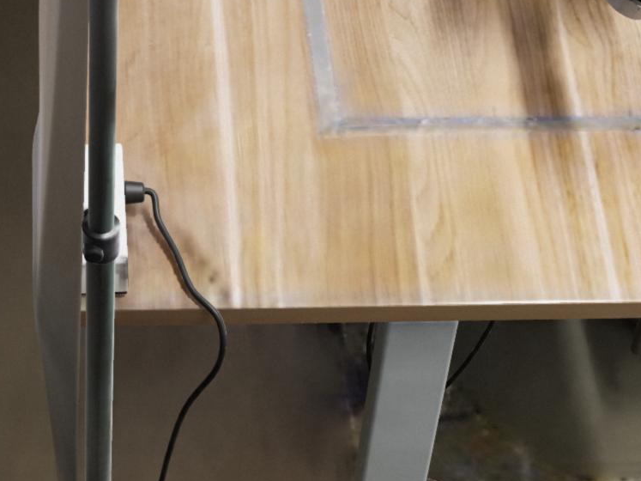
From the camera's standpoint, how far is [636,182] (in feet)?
6.78

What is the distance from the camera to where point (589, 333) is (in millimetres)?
3060

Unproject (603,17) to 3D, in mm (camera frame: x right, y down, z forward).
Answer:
(286, -225, 2209)

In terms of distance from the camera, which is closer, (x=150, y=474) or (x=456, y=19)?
(x=456, y=19)

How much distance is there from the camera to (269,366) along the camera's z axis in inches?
117.39

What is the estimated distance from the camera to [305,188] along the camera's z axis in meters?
2.03

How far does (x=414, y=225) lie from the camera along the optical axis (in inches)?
79.23

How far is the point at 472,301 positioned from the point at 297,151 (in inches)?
9.16

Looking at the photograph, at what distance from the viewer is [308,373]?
2979 millimetres

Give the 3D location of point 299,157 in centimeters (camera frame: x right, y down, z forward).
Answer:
(-2.0, -7.8, 205.6)

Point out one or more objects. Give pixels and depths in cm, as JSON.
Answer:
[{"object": "white box", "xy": [130, 188], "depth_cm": 197.2}]

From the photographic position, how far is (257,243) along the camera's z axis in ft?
6.51

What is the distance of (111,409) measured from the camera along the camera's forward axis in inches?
70.22

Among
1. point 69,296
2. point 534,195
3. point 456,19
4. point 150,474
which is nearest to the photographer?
point 69,296

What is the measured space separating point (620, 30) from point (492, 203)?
27.8 cm

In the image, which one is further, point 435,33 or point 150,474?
point 150,474

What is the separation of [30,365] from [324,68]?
0.97m

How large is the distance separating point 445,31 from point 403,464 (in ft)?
1.43
